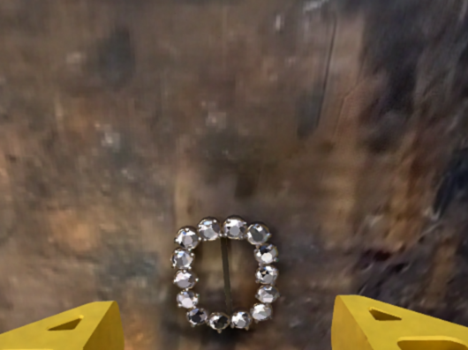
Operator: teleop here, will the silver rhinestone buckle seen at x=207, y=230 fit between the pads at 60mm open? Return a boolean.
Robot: true
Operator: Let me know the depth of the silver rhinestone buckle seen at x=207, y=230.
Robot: 9.5cm
